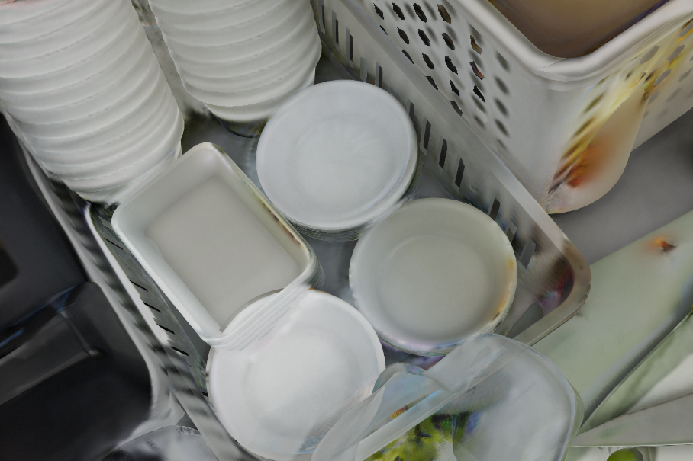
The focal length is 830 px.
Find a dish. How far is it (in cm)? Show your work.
Pixel: (329, 125)
Edges: (256, 153), (417, 153)
Size in pixels = 417 - 256 = 161 px
Physical size: about 7.6 cm
Distance = focal length * physical size / size in pixels = 830 * 7.6 / 161 = 39.2 cm
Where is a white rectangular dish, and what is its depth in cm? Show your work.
Pixel: (210, 215)
Edges: (159, 173), (278, 319)
Size in pixels = sqrt((278 - 159)^2 + (319 - 173)^2) = 188 px
Physical size: about 8.7 cm
Distance = focal length * physical size / size in pixels = 830 * 8.7 / 188 = 38.4 cm
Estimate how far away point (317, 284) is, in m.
0.37
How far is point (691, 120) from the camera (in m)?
0.42
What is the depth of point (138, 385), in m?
0.32
